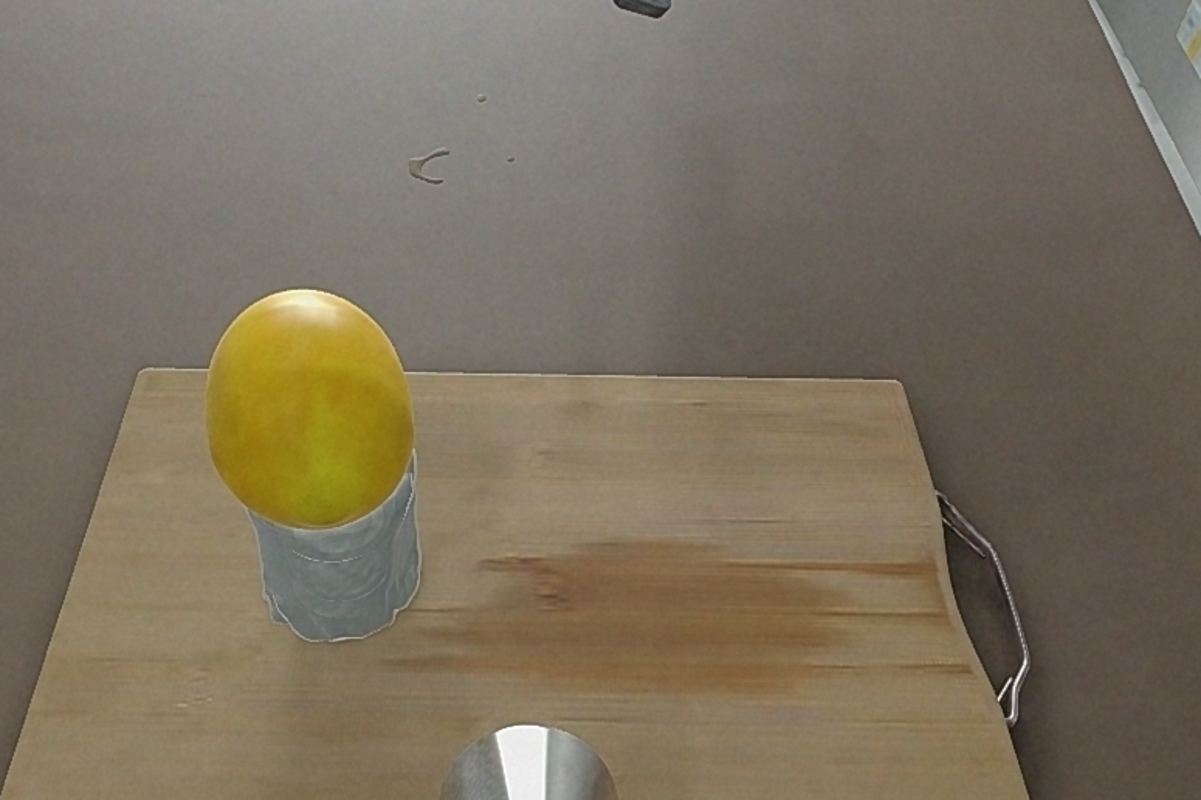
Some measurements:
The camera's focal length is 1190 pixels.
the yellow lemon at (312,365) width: 2.4 inches.
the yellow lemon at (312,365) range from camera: 13.5 inches.
